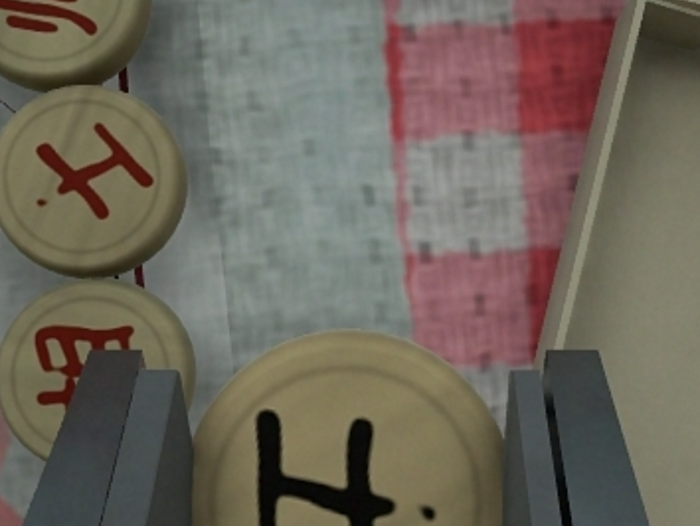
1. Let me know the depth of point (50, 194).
160 millimetres
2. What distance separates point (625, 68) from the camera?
157 millimetres
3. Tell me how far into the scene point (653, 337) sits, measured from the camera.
170 millimetres
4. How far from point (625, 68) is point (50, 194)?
85 millimetres
